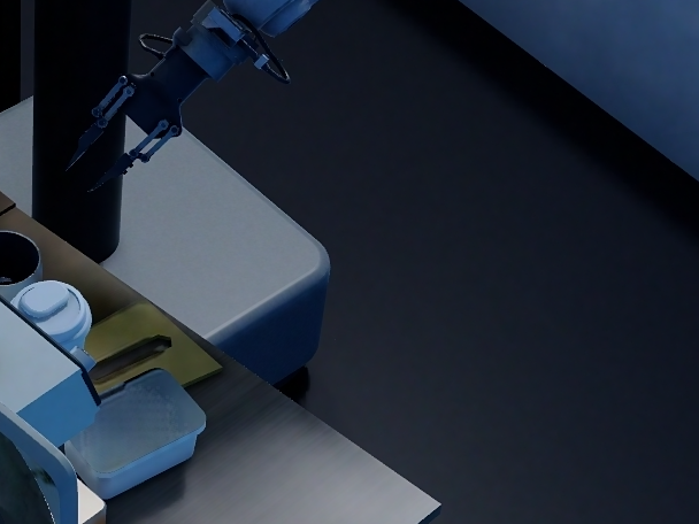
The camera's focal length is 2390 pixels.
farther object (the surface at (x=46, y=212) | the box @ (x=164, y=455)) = the surface at (x=46, y=212)
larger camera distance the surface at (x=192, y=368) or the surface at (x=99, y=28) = the surface at (x=99, y=28)
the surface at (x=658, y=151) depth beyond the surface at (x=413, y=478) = 0.57 metres
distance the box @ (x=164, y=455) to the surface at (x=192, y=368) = 0.16 metres
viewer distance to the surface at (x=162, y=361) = 2.76 metres
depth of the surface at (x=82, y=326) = 2.56 metres
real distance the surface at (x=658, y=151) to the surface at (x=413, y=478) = 0.89 metres
